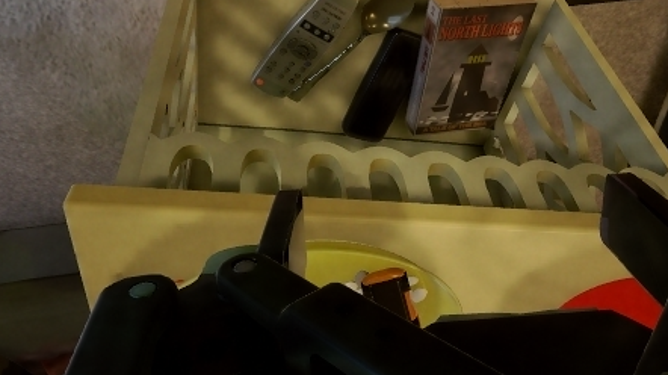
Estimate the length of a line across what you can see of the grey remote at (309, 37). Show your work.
True size ~ 5.0 cm
Opposite edges: (288, 22), (327, 51)
Size in the image = sqrt((327 - 288)**2 + (51 - 22)**2) = 49 px
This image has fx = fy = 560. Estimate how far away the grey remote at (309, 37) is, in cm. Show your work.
Depth = focal length * true size / size in the image = 560 * 5.0 / 49 = 57.1 cm
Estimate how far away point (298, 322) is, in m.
0.090
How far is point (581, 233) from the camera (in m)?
0.323
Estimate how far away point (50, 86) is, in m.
1.529
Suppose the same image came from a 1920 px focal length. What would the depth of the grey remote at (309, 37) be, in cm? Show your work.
Depth = focal length * true size / size in the image = 1920 * 5.0 / 49 = 195.9 cm
